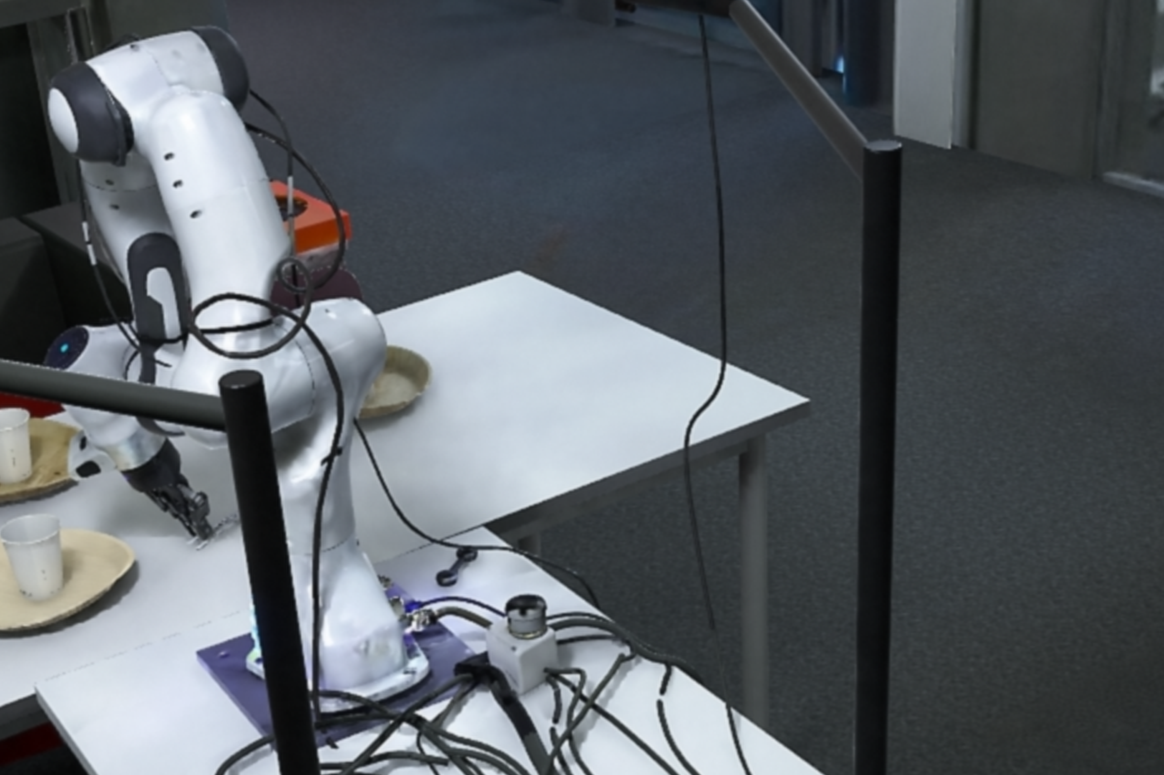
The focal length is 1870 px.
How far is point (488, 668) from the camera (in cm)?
201.6
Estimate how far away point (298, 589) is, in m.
2.021
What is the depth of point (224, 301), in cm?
189.9
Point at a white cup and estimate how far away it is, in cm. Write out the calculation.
Pixel: (5, 435)
Opposite edges: (1, 409), (4, 484)
Size in the image = √((4 − 1)² + (484 − 409)²) = 75 px
Physical size ≈ 10.9 cm
Distance = focal length × physical size ÷ size in the image = 1870 × 10.9 ÷ 75 = 271.8 cm
